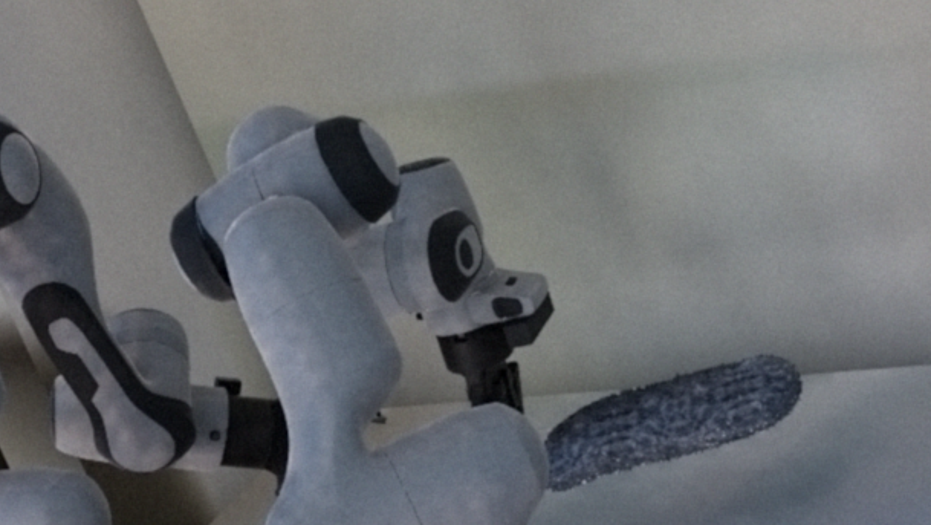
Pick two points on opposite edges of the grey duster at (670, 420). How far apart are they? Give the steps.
Physical span ≈ 8.0 cm
Edges: (660, 382), (681, 457)
Span in pixels = √((681 − 660)² + (457 − 382)²) = 78 px
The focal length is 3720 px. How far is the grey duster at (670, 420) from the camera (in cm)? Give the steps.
Distance from the camera = focal length × physical span ÷ span in pixels = 3720 × 8.0 ÷ 78 = 381.5 cm
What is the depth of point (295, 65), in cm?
422.4
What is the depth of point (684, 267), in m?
4.106
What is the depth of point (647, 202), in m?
4.086
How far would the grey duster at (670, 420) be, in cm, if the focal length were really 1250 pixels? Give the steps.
Distance from the camera = focal length × physical span ÷ span in pixels = 1250 × 8.0 ÷ 78 = 128.2 cm
